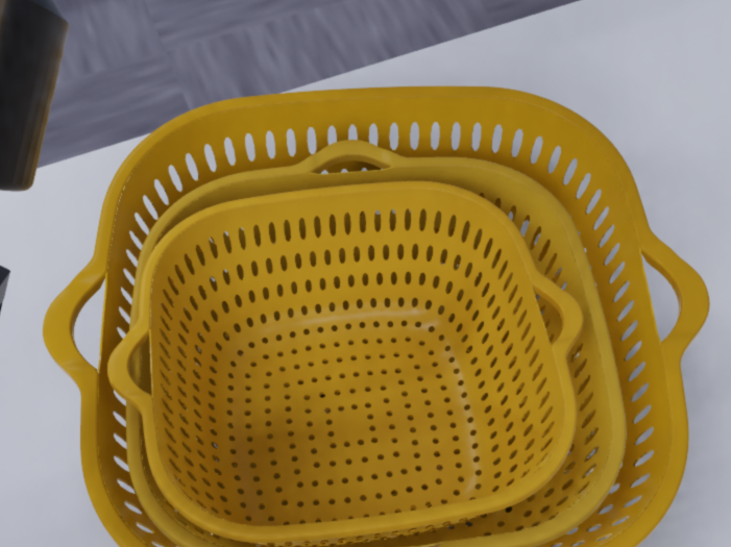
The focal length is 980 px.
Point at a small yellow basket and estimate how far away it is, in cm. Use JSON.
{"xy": [292, 537], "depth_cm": 28.6}
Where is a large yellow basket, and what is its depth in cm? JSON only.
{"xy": [630, 537], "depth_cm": 29.2}
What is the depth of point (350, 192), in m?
0.363
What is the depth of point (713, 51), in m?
0.485
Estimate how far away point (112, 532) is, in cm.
29.5
